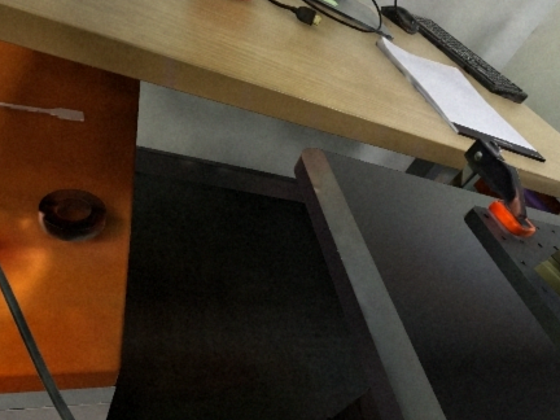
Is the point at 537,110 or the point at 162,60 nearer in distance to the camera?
the point at 162,60

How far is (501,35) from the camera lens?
1308 millimetres

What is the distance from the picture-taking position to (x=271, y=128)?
4.540 feet

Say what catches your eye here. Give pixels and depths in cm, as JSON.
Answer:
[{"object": "white plastic utensil", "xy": [68, 116], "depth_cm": 56.9}, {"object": "black keyboard", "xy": [455, 49], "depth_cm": 101.1}]

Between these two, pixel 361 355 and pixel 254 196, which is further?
pixel 254 196

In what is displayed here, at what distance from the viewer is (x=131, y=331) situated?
936 mm

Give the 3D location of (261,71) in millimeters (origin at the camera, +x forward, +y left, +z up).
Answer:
(392, 18, 137)

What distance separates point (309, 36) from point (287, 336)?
0.823 meters

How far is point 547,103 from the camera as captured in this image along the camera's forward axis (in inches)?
44.09

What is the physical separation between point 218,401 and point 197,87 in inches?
30.86

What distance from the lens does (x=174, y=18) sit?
39.8cm

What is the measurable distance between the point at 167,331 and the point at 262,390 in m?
0.287

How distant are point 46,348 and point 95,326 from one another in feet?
0.140

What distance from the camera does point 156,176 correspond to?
138.3 cm

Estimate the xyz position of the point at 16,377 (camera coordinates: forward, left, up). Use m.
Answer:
(0.316, 0.218, -0.140)

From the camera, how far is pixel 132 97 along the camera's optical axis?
2.225 ft

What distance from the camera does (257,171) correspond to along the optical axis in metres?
1.493

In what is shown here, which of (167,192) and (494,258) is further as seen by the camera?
(167,192)
